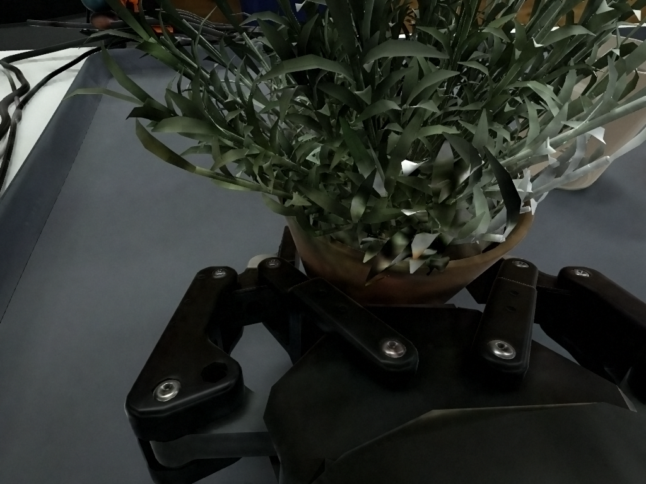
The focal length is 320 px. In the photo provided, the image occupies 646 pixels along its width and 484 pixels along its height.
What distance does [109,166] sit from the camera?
24.5 centimetres

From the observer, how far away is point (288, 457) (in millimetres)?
60

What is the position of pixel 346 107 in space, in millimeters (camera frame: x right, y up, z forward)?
(6, 32, 75)

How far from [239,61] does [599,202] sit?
1.204 feet

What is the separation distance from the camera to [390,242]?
70 millimetres

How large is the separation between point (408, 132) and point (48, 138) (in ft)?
0.92

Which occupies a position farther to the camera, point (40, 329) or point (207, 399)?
point (40, 329)

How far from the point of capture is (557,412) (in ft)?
0.13

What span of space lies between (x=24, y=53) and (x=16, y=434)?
1.392ft

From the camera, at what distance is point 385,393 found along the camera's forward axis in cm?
7.1

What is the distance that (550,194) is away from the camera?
0.24m

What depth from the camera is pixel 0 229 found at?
18.0cm

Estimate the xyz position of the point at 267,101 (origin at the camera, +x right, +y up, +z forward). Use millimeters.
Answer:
(-17, 43, 98)

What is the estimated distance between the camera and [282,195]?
0.267ft

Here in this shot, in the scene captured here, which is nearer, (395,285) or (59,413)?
(395,285)

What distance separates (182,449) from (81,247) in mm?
176

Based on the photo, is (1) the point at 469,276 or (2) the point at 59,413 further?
(2) the point at 59,413
